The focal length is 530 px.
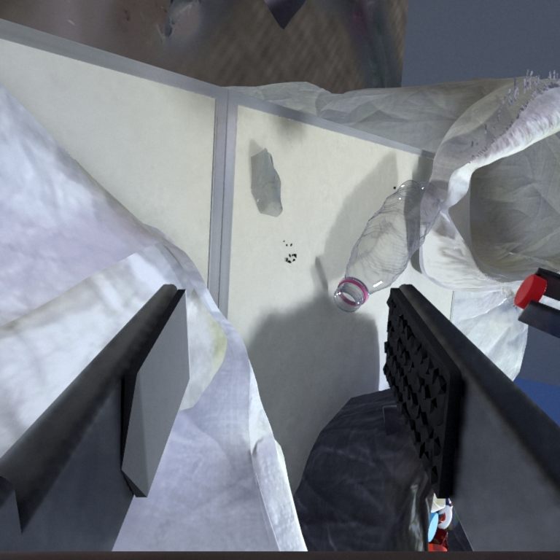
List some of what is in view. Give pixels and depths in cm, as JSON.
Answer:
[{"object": "translucent grey scrap", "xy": [260, 189], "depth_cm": 39.9}, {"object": "clear plastic bottle", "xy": [377, 245], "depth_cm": 51.6}, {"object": "red plastic bottle cap", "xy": [534, 286], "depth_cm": 44.1}]

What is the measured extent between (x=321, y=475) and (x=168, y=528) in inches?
8.35

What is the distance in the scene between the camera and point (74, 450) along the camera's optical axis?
0.222 ft

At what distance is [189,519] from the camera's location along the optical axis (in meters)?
0.316

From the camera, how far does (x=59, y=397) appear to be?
7.8cm

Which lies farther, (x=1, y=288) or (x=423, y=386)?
(x=1, y=288)

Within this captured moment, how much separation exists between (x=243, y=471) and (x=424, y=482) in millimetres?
185

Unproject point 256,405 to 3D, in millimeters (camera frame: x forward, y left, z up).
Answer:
(343, 15, -81)

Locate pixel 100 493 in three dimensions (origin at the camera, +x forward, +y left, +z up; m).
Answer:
(0.077, 0.026, -0.031)

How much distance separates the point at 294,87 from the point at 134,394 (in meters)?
1.154

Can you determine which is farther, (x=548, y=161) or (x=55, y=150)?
(x=548, y=161)

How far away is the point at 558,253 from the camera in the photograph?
936 mm

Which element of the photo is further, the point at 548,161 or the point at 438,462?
the point at 548,161

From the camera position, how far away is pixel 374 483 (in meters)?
0.449

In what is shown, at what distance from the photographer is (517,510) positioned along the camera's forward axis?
0.067 meters

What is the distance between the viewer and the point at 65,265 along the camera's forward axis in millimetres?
239

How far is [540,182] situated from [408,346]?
1125 millimetres

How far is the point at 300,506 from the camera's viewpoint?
19.33 inches
